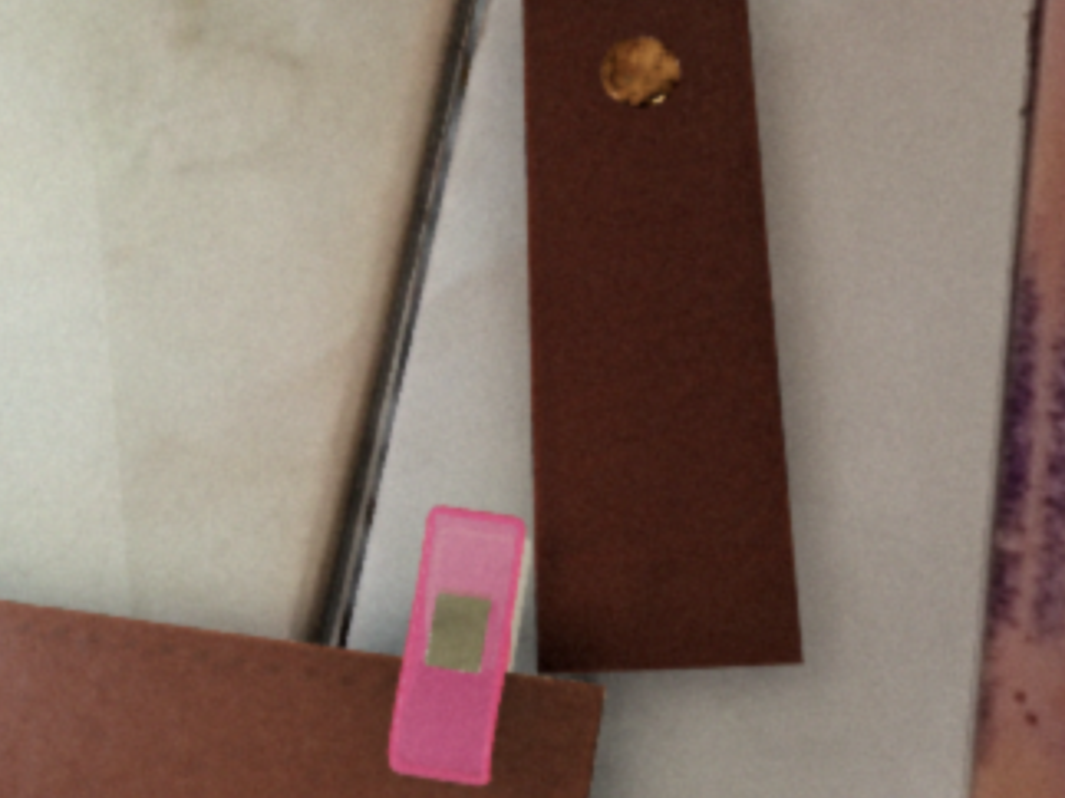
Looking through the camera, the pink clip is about 9.3 inches away.
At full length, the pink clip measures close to 1.1 inches.
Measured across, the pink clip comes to 0.5 inches.
